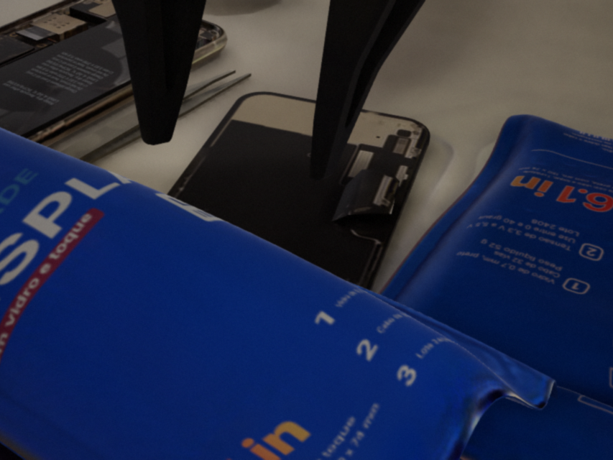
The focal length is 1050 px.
Prompt: Between pixel (609, 429) and pixel (403, 263), what's closest to the camera?
Response: Pixel (609, 429) is closer.

Prompt: How far from the camera would you say pixel (497, 453) is?
Response: The camera is 23.6 centimeters from pixel (497, 453).

Prompt: How do pixel (71, 19) and pixel (47, 385) compare, which is closer to the camera?
Response: Pixel (47, 385), it seems.

Prompt: Tell me how far into the scene pixel (554, 427) sits, measured from the camera.
Response: Around 23.6 centimeters.

Prompt: From the camera, how far is pixel (133, 426)?
Response: 16.9 centimeters.

Prompt: Can you measure pixel (47, 385) to pixel (133, 426)?
Response: Straight line: 1.8 centimeters.

